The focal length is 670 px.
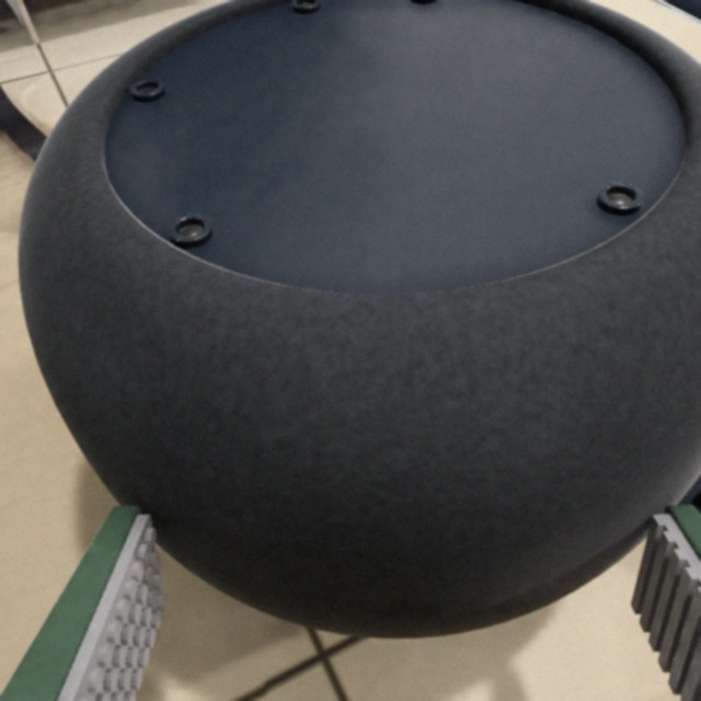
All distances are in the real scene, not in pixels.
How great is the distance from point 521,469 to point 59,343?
0.077 meters

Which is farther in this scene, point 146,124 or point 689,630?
point 146,124

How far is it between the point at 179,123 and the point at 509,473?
0.304ft

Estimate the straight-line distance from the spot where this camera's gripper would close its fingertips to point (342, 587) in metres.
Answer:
0.028

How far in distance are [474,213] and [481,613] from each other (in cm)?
7.3

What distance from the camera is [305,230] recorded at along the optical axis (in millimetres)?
110

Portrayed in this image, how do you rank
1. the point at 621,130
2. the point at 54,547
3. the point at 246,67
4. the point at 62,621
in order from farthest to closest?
the point at 54,547 → the point at 246,67 → the point at 621,130 → the point at 62,621

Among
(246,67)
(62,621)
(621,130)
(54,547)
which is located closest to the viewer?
(62,621)

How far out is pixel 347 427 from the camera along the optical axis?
93 mm

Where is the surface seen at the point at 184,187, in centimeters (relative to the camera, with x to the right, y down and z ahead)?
(-2.9, -2.9, 12.0)

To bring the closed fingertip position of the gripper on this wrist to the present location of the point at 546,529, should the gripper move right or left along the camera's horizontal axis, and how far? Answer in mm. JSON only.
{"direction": "right", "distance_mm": 21}

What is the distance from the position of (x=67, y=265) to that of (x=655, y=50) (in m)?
0.122

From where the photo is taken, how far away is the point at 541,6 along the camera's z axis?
0.159 m

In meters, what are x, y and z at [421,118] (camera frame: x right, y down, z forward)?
(0.014, -0.045, 0.131)

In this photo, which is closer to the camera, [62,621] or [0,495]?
[62,621]

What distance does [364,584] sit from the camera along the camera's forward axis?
4.37 inches

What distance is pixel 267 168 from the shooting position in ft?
0.401

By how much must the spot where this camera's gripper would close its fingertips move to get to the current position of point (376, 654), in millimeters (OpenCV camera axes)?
(-2, 59, 63)

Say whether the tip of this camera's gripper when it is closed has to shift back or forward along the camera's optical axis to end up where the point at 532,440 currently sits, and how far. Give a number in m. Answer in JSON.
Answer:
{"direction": "back", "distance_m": 0.044}

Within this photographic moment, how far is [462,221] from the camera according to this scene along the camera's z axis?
110 millimetres

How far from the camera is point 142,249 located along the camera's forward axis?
0.345ft

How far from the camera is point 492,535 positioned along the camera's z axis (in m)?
0.102

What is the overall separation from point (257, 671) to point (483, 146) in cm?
16.1

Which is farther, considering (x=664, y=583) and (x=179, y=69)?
(x=179, y=69)

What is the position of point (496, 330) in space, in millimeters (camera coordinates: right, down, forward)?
(20, -3, 92)

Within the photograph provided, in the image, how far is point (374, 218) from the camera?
0.365 ft

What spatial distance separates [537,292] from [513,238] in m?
0.015
